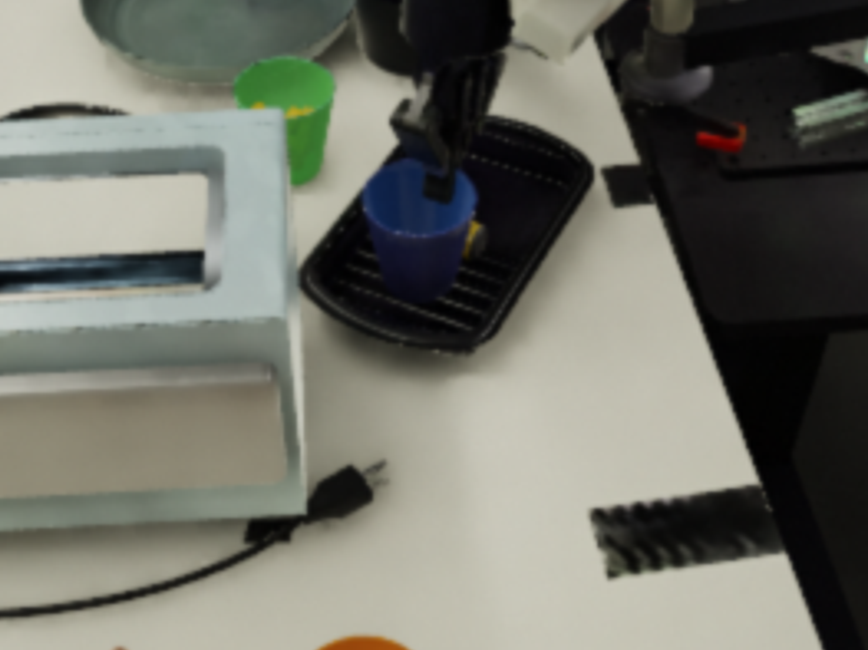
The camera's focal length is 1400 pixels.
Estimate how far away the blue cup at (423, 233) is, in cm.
95.2
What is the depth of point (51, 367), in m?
0.745
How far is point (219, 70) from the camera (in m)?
1.160
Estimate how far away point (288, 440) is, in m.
0.798
